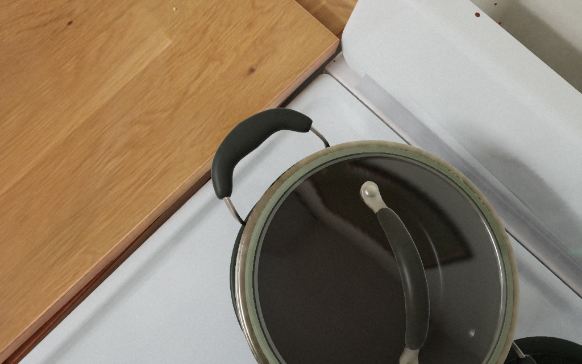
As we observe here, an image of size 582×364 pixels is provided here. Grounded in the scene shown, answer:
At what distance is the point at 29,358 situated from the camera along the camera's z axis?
0.329 meters

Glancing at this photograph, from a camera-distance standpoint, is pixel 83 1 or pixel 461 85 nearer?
pixel 461 85

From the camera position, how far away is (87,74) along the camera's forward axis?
0.367 m

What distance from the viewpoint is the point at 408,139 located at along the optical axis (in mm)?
405

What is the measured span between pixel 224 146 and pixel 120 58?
0.535ft

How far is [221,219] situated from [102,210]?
97 mm

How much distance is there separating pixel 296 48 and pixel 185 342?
0.891 feet

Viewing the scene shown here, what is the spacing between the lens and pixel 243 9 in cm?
39.1

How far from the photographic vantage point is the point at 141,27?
0.379 m

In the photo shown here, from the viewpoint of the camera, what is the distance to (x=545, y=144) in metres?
0.326

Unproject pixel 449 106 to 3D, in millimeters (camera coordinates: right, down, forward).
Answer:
(135, -65, 363)

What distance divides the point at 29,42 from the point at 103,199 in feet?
0.505

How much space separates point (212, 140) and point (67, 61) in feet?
0.466

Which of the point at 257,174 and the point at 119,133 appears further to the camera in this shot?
the point at 257,174

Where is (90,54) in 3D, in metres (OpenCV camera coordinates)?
(-0.174, -0.110, 0.370)

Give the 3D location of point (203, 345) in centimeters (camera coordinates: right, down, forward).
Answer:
(-7.2, 13.4, 35.1)

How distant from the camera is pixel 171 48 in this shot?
1.239 feet

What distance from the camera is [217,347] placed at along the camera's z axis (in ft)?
1.153

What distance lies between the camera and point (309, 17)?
1.296 ft

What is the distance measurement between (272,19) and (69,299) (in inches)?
11.81

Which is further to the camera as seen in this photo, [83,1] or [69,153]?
[83,1]
